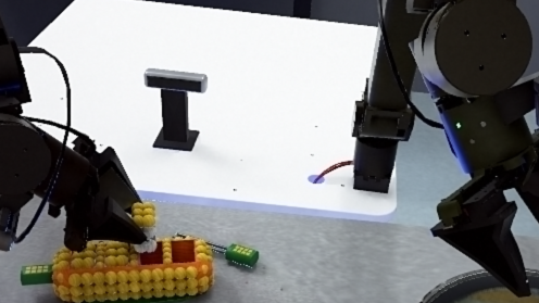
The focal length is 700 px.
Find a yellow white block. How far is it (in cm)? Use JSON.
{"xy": [147, 218], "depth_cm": 74.6}
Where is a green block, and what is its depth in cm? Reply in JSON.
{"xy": [240, 252], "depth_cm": 86.0}
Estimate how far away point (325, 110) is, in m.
1.220
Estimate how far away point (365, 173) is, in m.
1.011
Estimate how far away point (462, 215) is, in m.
0.486
